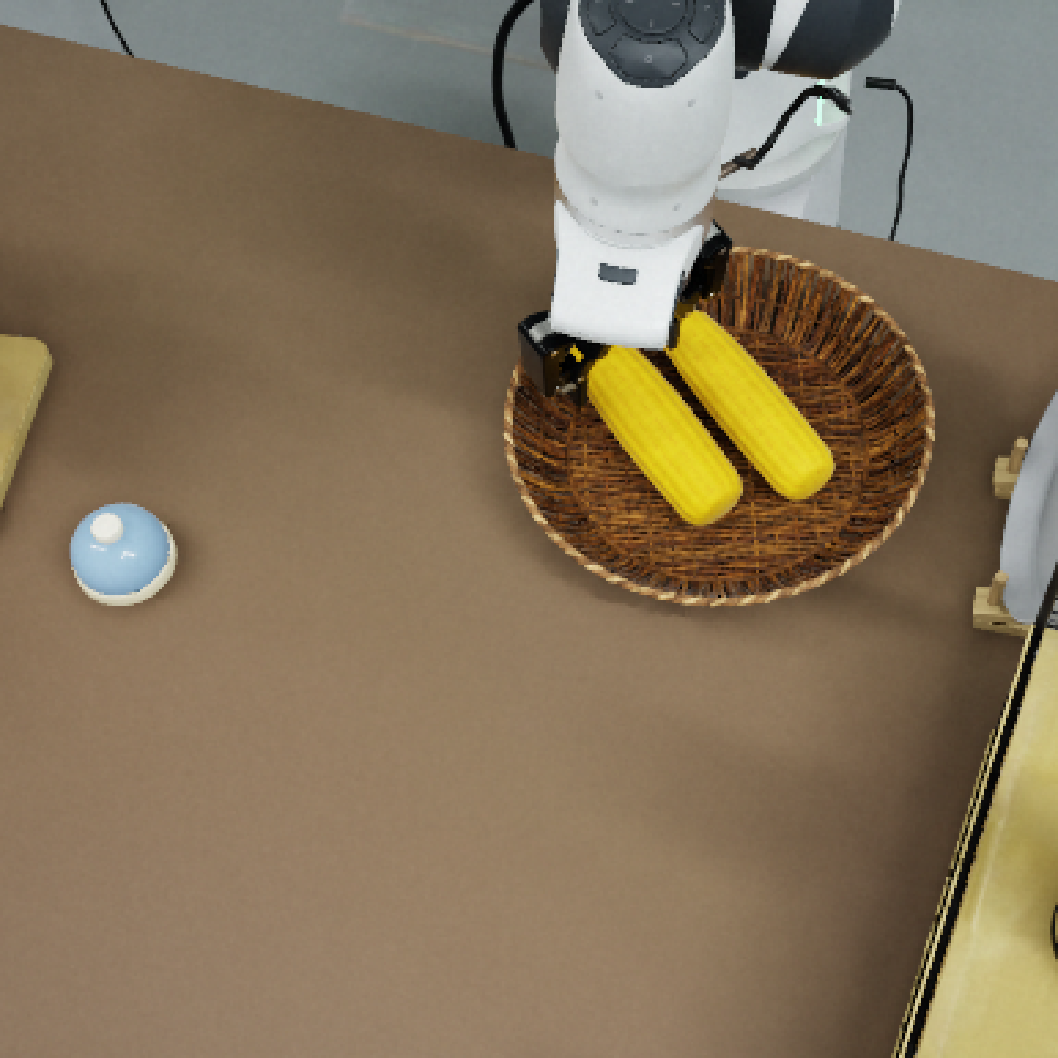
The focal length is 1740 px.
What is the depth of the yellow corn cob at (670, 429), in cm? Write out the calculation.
Physical size ≈ 4.9 cm
Edges: (633, 459), (693, 411)
Size in the image = √((693 − 633)² + (459 − 411)²) = 77 px
Distance from the camera = focal length × physical size ÷ size in the image = 1740 × 4.9 ÷ 77 = 110.7 cm
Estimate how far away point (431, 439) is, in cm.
118.0
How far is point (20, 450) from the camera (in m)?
1.187
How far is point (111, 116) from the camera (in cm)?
133.9
